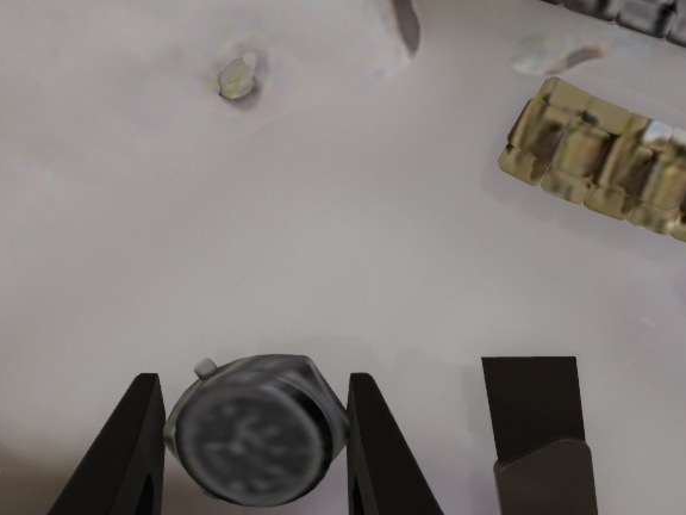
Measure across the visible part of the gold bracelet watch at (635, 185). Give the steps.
Real size: about 1.7 cm
Edges: (618, 220), (666, 124)
Size in pixels = sqrt((666 - 618)^2 + (220 - 124)^2) = 107 px
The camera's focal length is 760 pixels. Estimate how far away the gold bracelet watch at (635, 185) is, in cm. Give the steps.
Distance = focal length * real size / size in pixels = 760 * 1.7 / 107 = 12.1 cm
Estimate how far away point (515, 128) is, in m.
0.12
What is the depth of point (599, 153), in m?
0.12
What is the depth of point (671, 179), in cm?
12.2
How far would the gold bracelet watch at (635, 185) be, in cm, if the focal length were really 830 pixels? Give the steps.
Distance = focal length * real size / size in pixels = 830 * 1.7 / 107 = 13.2 cm
